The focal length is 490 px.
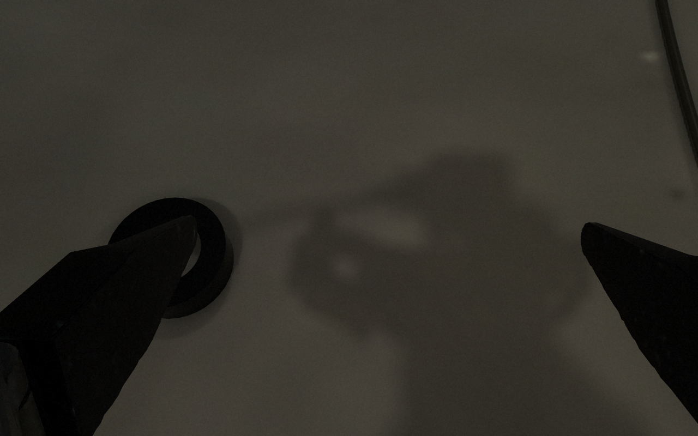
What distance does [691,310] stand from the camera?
0.083m

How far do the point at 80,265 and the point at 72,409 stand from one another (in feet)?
0.083

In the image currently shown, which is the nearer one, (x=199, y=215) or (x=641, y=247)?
(x=641, y=247)

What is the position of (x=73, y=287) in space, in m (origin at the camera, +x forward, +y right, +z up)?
(0.080, -0.045, -0.011)

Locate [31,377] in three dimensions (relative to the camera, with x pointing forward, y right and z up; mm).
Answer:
(70, -46, -23)

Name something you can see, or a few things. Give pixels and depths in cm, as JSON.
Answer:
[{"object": "long thin rod", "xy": [686, 106], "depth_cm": 28.9}]

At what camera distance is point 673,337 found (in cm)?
8.8

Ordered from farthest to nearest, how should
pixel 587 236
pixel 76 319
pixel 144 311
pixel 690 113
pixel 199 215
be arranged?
pixel 690 113 > pixel 199 215 > pixel 587 236 > pixel 144 311 > pixel 76 319

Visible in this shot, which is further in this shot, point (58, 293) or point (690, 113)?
point (690, 113)

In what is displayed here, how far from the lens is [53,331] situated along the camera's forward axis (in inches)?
2.74

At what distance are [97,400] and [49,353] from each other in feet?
0.049

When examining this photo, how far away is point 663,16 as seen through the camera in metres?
0.322

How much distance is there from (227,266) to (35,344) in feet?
0.578

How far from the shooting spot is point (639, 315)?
0.321 feet

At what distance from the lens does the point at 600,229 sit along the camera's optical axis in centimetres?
11.4

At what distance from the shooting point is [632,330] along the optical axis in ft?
0.330

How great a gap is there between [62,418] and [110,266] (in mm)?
25

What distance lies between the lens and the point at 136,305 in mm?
93
